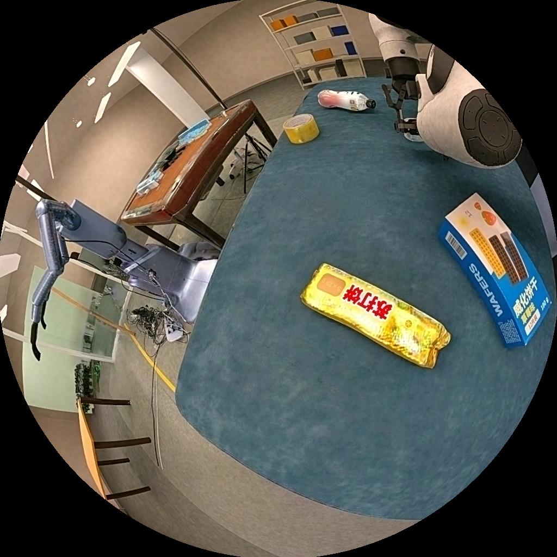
Prompt: Any idea how far the spot at pixel (220, 282) is from the spot at pixel (418, 128)?
a: 456mm
b: 1546mm
c: 685mm
d: 1029mm
Response: a

Prompt: Can you tell how far the spot at pixel (409, 354) is from the camera?
a: 277mm
b: 774mm
c: 166mm
d: 463mm
Response: c

Prompt: Distance from the snack package seen at (407, 340) to the cookie box seen at (466, 235)?
a: 80mm
b: 114mm
c: 57mm
d: 161mm
Response: d

Prompt: How far is the cookie box seen at (466, 235) from me, looking through this camera?
a: 77mm
b: 162mm
Response: b

Prompt: Hey, which is nearer the camera, the spot at pixel (383, 390) or the spot at pixel (375, 246)?
a: the spot at pixel (375, 246)
b: the spot at pixel (383, 390)
Response: b

